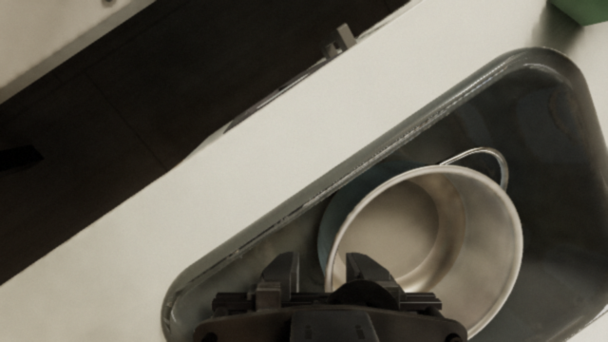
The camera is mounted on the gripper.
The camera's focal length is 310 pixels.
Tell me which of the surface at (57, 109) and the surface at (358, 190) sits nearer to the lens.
The surface at (358, 190)
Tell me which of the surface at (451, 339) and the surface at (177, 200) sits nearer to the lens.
The surface at (451, 339)
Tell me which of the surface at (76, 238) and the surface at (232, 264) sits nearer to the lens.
The surface at (76, 238)
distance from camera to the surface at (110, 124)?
626 mm
